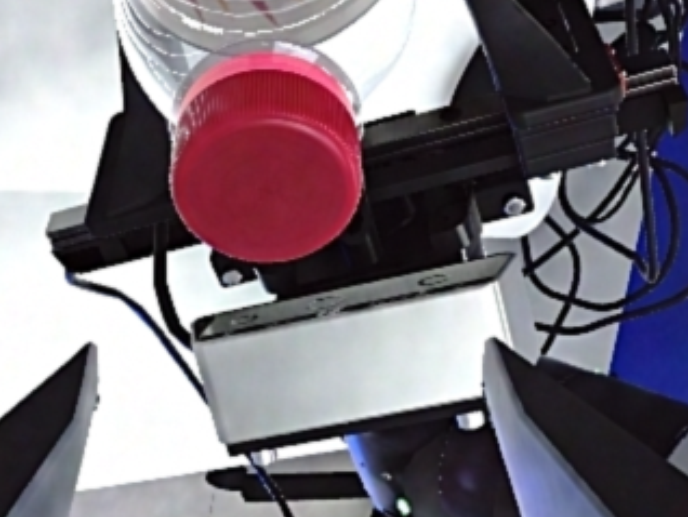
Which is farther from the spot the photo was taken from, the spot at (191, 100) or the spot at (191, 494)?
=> The spot at (191, 494) is the more distant one.
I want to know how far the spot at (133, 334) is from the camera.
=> I'd estimate 52.2 cm.
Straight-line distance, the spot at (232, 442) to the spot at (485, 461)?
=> It's about 10.3 cm.
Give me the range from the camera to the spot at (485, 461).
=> Approximately 32.5 cm.
